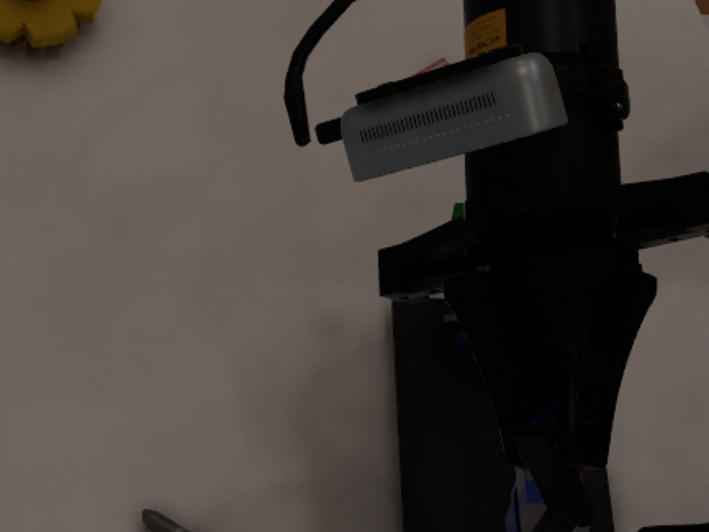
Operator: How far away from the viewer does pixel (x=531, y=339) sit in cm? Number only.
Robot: 69.9
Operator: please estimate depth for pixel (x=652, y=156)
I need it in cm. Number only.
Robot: 121.3
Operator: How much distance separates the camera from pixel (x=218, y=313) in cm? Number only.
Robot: 110.1
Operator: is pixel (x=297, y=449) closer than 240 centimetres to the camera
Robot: Yep
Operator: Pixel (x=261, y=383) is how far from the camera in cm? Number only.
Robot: 107.5
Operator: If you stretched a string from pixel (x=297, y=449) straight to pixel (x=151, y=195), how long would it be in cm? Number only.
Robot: 19.6
